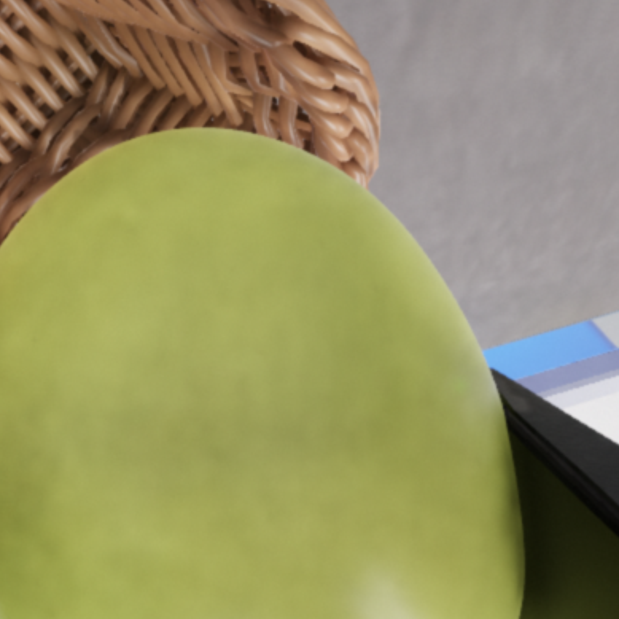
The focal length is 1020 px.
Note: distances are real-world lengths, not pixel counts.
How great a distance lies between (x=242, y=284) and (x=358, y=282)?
0.042 ft

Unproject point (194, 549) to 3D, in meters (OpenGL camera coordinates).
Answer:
(-0.010, -0.020, -0.085)

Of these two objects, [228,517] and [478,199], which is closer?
[228,517]

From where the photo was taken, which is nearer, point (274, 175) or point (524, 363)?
point (274, 175)

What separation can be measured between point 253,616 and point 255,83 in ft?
0.42

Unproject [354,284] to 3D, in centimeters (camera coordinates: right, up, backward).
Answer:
(0.4, 0.2, -9.9)

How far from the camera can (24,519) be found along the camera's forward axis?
0.09 meters

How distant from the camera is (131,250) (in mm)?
95

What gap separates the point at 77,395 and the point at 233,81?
0.12 metres

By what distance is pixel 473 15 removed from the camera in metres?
0.27

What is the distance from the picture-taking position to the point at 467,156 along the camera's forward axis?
0.30 meters

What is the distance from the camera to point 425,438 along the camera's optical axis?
3.88 inches

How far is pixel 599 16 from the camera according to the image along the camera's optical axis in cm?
28.7

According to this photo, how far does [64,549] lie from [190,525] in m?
0.01

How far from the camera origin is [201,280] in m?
0.09

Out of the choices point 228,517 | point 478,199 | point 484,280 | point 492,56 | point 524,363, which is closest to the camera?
point 228,517

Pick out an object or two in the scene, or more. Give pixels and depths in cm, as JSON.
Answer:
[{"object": "green fruit", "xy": [186, 363], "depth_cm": 8.9}]

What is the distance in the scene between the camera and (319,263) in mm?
98
